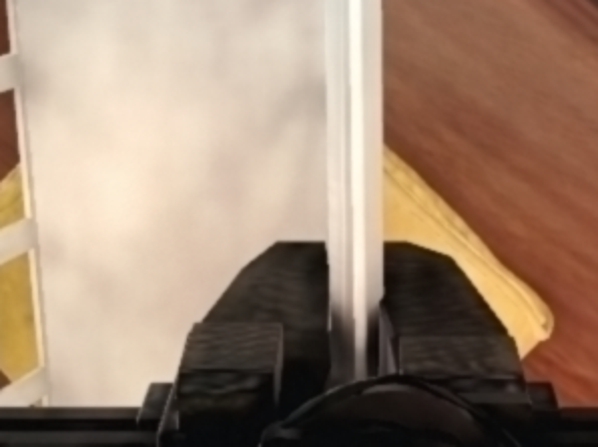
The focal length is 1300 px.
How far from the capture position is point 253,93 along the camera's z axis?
0.227 m

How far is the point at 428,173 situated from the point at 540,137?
0.024 meters

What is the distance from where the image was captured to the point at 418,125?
0.258 metres

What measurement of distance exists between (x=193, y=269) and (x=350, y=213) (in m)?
0.077

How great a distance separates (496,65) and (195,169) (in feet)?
0.204

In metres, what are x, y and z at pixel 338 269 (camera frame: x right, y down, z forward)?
(0.005, 0.006, 0.174)

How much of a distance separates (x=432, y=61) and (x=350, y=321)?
0.299 feet

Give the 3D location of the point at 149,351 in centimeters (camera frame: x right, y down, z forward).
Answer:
(-2.9, 2.5, 25.1)

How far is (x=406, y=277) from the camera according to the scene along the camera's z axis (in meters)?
0.177

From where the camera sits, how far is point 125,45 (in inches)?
9.09

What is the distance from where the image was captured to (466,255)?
25.4 cm

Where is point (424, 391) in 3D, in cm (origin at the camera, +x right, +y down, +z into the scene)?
(1.4, 1.8, 14.1)

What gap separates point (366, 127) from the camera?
15.7 centimetres

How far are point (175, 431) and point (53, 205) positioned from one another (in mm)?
107

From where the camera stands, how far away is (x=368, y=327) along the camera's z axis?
16.6cm

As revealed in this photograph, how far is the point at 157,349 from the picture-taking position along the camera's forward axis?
251 millimetres

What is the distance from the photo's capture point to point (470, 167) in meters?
0.258
